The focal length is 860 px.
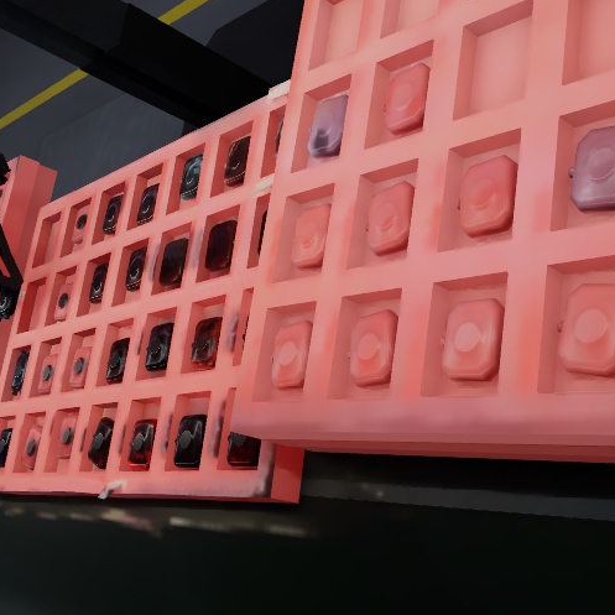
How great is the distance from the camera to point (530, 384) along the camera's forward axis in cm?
38.5

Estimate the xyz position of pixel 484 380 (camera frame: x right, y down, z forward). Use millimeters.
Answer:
(86, 35, 414)

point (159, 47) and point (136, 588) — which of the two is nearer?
point (136, 588)

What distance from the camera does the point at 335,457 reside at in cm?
57.4

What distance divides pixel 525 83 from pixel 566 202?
3.25 inches

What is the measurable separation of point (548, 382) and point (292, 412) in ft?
0.55

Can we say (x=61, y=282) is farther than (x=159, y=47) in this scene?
No

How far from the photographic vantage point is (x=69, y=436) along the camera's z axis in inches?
32.21

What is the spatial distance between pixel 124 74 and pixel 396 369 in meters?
1.26

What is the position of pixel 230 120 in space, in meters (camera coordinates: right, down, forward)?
(-0.067, -0.163, 0.755)

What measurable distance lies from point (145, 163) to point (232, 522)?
0.39 m

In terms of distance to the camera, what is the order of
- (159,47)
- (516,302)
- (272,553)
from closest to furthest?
(516,302), (272,553), (159,47)

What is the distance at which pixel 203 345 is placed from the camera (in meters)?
0.69

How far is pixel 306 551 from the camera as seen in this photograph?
0.57 metres

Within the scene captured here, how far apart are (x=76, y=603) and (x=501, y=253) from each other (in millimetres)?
545

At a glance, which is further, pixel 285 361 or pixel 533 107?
pixel 285 361

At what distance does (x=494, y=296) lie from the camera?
430 millimetres

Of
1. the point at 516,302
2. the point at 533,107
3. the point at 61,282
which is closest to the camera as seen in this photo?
the point at 516,302

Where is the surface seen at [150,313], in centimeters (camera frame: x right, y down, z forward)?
(-13.8, 0.5, 76.8)

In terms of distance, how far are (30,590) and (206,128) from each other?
47.0 centimetres

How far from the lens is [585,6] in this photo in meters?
0.44

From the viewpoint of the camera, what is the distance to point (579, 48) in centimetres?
43.3

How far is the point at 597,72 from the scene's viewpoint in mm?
420
